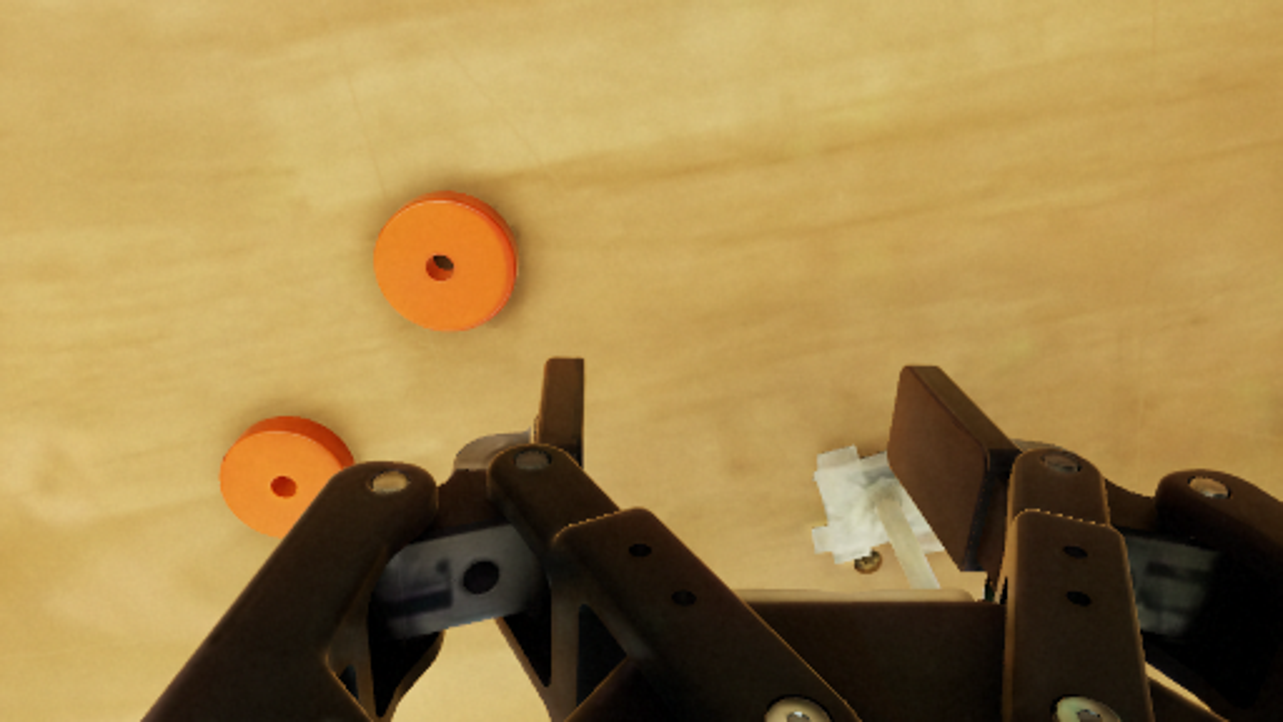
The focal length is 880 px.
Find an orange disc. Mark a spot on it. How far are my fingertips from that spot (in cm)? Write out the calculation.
Where the fingertips would meet: pixel (736, 395), depth ≈ 17.4 cm
Orange disc: pixel (419, 219), depth ≈ 22.5 cm
Forward = object depth - fingertip depth = 22.5 - 17.4 = 5.1 cm
Right of the fingertips ≈ -7.6 cm
Down from the fingertips ≈ -4.3 cm
Distance = √(forward² + right² + down²) = √(5.1² + (-7.6)² + (-4.3)²) = 10.1 cm
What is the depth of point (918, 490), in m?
0.159
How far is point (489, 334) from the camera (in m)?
0.249
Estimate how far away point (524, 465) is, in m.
0.119
